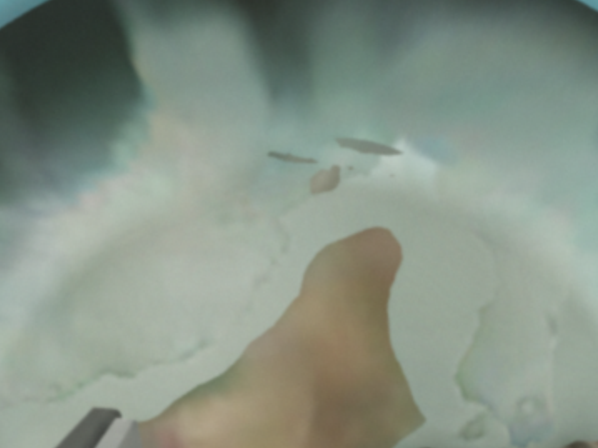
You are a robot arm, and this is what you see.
Relative to the gripper's current aim, how far over and up or down is the spot at (480, 194)? right by 1.4 inches and up by 1.4 inches
How distant is the spot at (157, 175) from the gripper fingertips? 3.5 inches
What vertical offset, in the gripper frame, lies between the spot at (227, 94) and the gripper's approach axis? up by 2.3 inches
Checking alignment with the spot at (227, 94): does the arm go left or right? left
How far ahead of your fingertips is the spot at (227, 94), counting only the way the gripper faces? 1.8 inches
